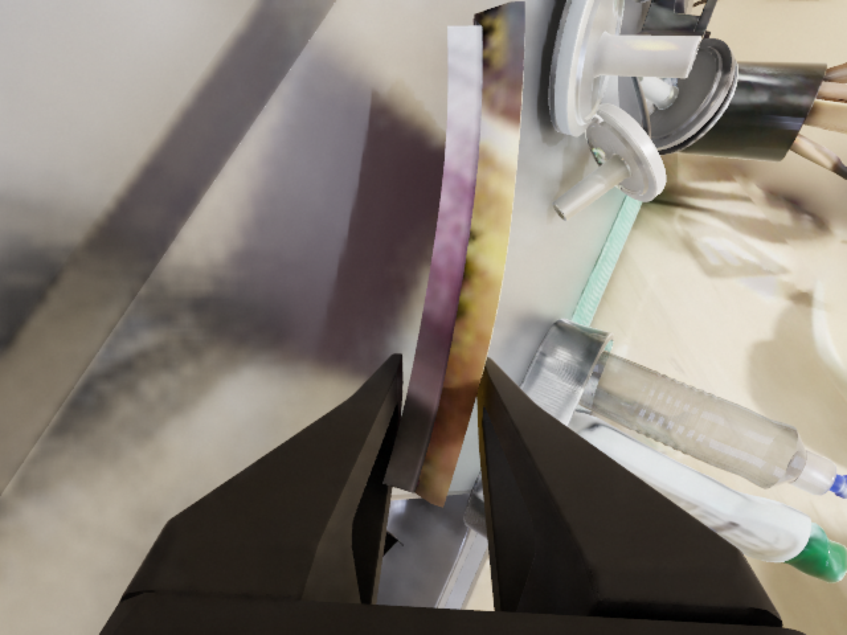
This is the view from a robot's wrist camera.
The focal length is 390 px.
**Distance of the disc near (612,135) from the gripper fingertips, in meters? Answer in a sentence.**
Right now, the disc near (612,135) is 0.222 m from the gripper tips.

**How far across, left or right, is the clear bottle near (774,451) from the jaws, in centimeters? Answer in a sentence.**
The left-right offset of the clear bottle near (774,451) with respect to the end effector is 27.3 cm to the right.

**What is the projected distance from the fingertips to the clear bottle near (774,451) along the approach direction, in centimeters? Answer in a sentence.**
For the fingertips to be even with the clear bottle near (774,451), the arm must advance 12.5 cm.

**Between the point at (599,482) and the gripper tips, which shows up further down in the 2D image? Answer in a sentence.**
In the 2D image, the point at (599,482) appears further down.

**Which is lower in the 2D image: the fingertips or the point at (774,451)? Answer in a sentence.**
In the 2D image, the point at (774,451) appears lower than the fingertips.

